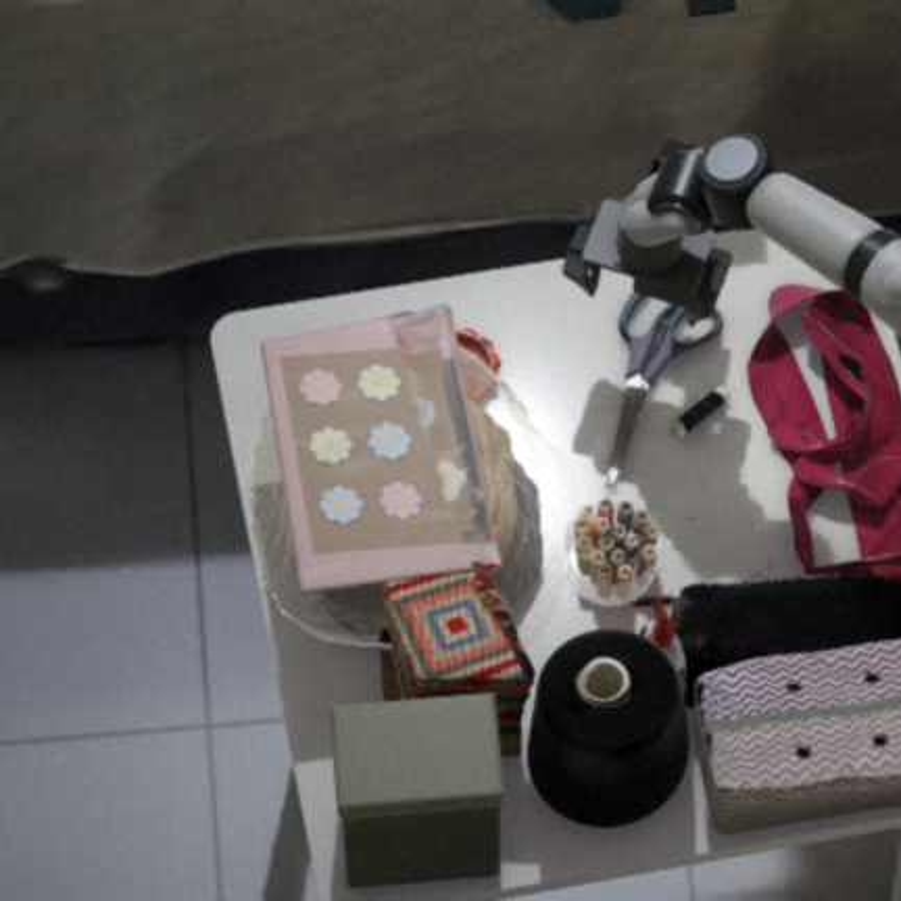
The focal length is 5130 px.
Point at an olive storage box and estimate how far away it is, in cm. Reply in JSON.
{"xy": [430, 835], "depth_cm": 422.2}
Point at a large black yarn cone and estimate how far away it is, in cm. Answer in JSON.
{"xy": [589, 722], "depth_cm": 420.7}
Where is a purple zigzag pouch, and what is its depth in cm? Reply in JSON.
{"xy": [856, 743], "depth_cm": 424.7}
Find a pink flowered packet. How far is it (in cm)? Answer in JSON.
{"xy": [338, 453], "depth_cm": 435.2}
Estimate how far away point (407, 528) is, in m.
4.320
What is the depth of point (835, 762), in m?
4.235
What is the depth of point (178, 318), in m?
5.374
